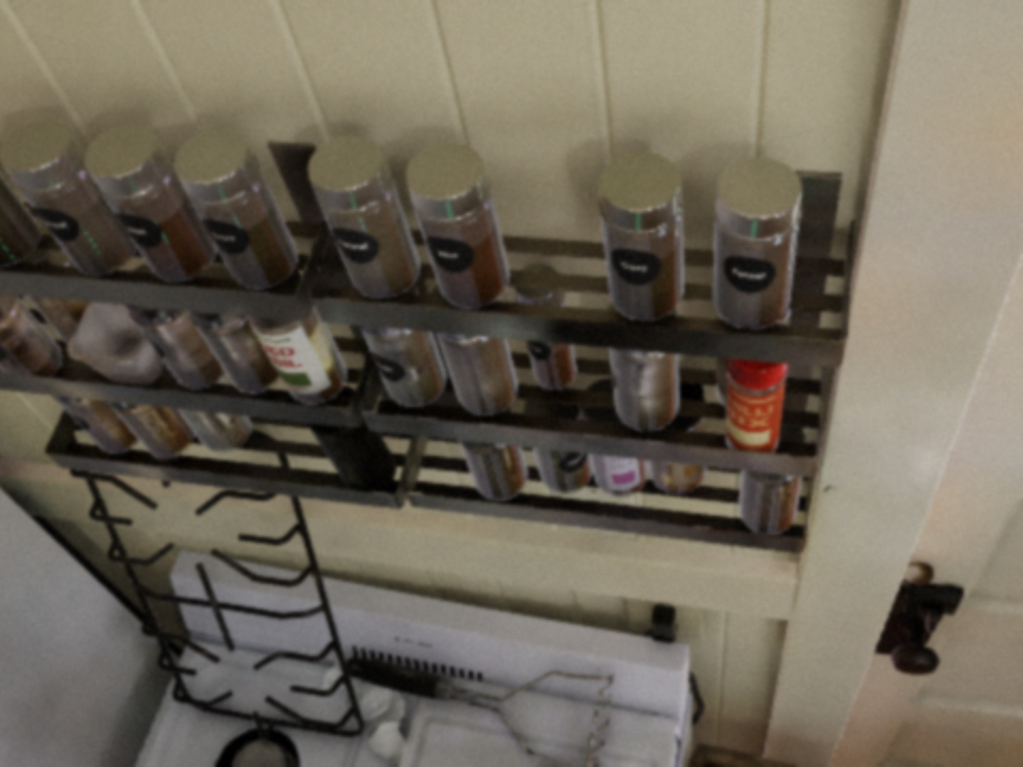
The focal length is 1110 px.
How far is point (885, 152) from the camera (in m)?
0.56
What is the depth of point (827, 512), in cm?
89.1
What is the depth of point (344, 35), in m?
0.59
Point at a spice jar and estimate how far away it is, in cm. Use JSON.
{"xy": [226, 207], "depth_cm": 62.0}
